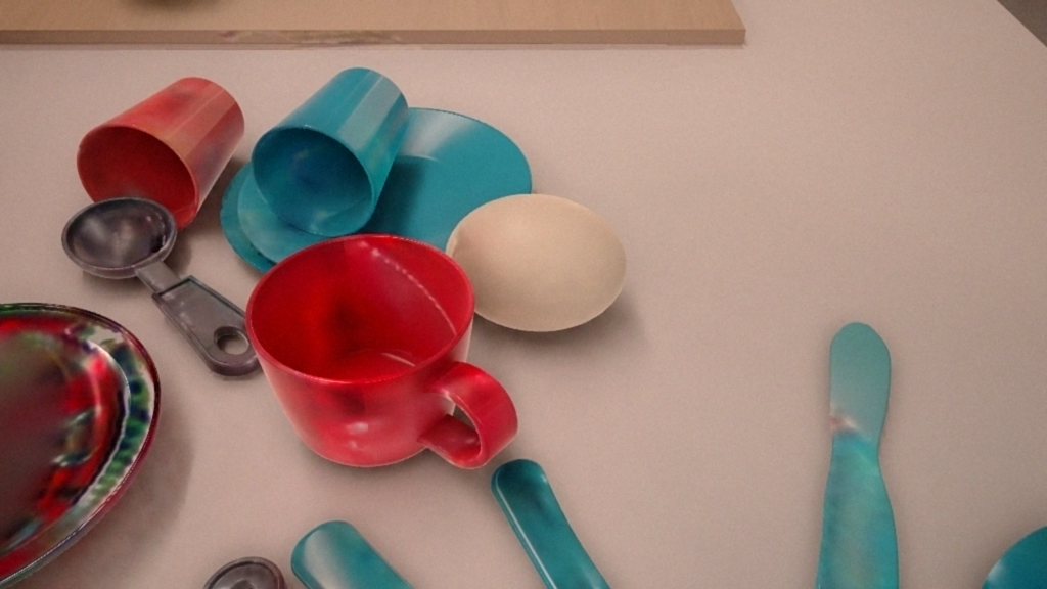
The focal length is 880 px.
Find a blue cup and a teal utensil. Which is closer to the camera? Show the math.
Blue cup: at (340, 163), depth ≈ 32.4 cm
Teal utensil: at (529, 517), depth ≈ 22.3 cm
Compare the depths: 22.3 < 32.4
Closer: teal utensil
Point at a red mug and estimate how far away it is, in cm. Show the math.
Pixel: (333, 329)
Endpoints: (334, 238), (411, 456)
Apparent span = √((411 − 334)² + (456 − 238)²) = 231 px
True span ≈ 6.4 cm
Distance from the camera = focal length × true span / apparent span = 880 × 6.4 / 231 = 24.4 cm
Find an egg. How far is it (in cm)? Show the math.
Pixel: (546, 252)
Endpoints: (507, 196), (573, 326)
Apparent span = √((573 − 507)² + (326 − 196)²) = 146 px
True span ≈ 4.3 cm
Distance from the camera = focal length × true span / apparent span = 880 × 4.3 / 146 = 25.9 cm
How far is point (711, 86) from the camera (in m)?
0.398
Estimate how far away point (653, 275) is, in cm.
29.9
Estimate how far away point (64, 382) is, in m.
0.242
